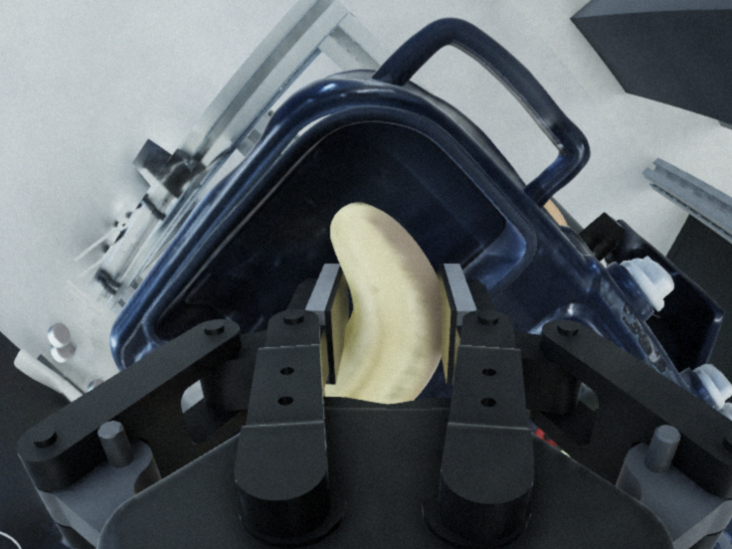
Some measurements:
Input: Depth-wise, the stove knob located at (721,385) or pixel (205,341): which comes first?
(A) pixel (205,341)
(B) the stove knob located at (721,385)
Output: (A) pixel (205,341)
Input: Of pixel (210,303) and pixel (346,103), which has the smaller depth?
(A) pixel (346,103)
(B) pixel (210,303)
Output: (A) pixel (346,103)
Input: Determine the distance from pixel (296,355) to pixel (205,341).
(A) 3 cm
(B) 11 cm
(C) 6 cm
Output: (A) 3 cm
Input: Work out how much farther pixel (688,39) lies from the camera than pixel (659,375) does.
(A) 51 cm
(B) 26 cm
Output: (B) 26 cm
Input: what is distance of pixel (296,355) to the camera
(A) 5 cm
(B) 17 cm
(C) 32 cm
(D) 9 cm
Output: (D) 9 cm
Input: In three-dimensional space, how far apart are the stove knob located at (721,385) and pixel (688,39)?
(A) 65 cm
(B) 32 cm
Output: (B) 32 cm
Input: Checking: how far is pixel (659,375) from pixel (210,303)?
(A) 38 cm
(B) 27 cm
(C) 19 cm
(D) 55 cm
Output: (C) 19 cm
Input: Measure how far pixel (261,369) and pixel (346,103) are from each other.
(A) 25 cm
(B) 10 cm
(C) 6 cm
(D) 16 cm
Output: (B) 10 cm
